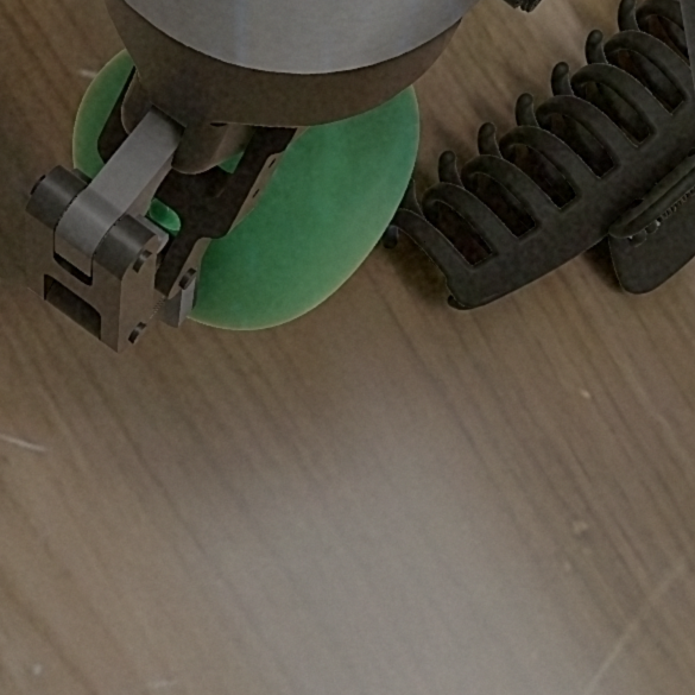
What depth would a depth sensor at the camera report for the spot at (423, 229)?

about 0.882 m

How far does the spot at (683, 396) sit from the spot at (391, 79)?

about 0.230 m

What's the range from the camera to the spot at (683, 396)?

about 0.906 m

Q: distance between the spot at (585, 190) and the spot at (429, 443)?

about 0.073 m

Depth estimate for the spot at (297, 419), please.

about 0.897 m

